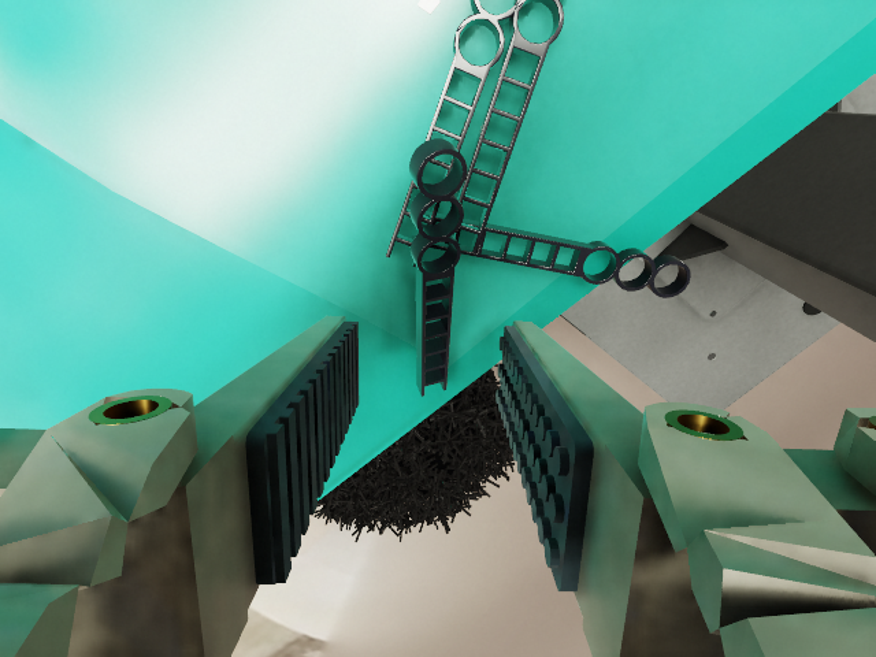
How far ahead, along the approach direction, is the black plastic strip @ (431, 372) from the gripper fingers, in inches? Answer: 0.9 in more.
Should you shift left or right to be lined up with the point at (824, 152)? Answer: Right!
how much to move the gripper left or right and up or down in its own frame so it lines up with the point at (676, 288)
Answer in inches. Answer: Move the gripper 2.4 in right and 0.6 in up.
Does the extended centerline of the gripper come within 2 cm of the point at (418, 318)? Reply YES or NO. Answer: YES
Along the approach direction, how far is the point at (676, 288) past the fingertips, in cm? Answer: Approx. 1.8 cm.
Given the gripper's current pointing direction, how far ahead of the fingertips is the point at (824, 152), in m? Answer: Approx. 0.301 m.
